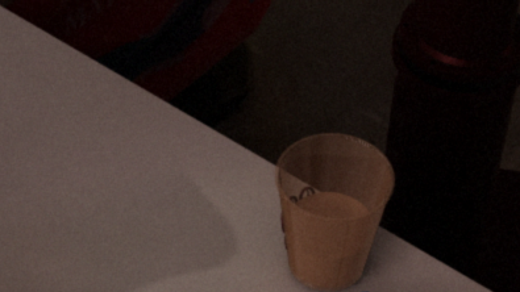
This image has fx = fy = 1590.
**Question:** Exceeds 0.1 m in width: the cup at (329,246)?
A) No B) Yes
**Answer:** A) No

